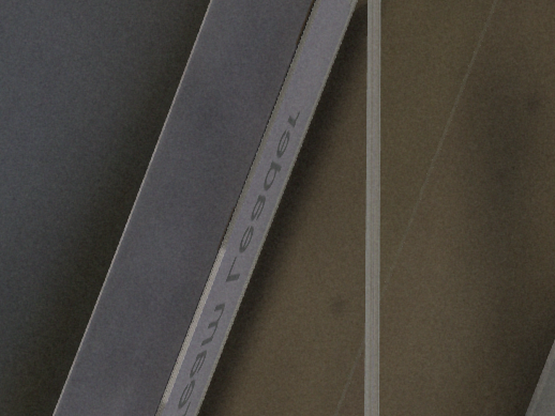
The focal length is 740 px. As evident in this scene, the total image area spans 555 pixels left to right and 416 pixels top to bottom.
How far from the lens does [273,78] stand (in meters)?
0.268

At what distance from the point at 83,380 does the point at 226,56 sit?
11.4 centimetres

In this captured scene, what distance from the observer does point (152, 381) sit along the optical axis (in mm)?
268

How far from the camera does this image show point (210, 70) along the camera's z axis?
0.799ft

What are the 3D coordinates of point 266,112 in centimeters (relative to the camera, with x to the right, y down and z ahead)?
(-0.4, -3.4, 27.1)

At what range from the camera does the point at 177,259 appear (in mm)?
258

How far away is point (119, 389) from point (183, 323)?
3.2 centimetres

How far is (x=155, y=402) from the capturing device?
27.2 centimetres

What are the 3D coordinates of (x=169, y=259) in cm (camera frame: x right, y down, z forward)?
(-3.6, 1.8, 25.5)

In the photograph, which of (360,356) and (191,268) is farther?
(191,268)

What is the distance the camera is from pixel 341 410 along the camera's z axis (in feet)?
0.788

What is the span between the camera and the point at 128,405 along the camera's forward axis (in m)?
0.262

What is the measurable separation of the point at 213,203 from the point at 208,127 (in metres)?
0.028

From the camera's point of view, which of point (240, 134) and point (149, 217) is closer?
point (149, 217)

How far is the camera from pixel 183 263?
0.261m

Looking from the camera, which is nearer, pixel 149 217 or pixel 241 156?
pixel 149 217

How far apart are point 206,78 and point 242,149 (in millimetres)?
33

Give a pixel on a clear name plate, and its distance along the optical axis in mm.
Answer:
[542, 176], 130 mm
